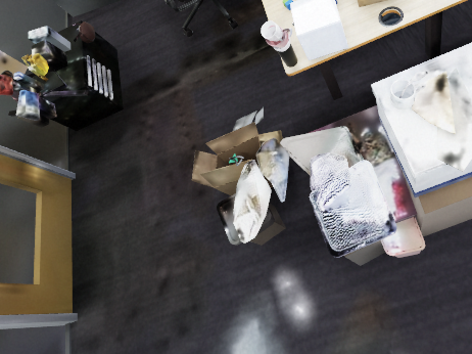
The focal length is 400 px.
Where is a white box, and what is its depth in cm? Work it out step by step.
Location: (310, 28)
Opposite edges: (296, 32), (340, 17)
Size in pixels = √((340 − 296)² + (32 − 17)²) = 46 px
Actual size ≈ 16.1 cm
Distance = focal length × actual size ÷ size in pixels = 400 × 16.1 ÷ 46 = 140.0 cm
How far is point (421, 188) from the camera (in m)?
1.341
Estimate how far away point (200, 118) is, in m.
2.700
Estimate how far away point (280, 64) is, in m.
2.667
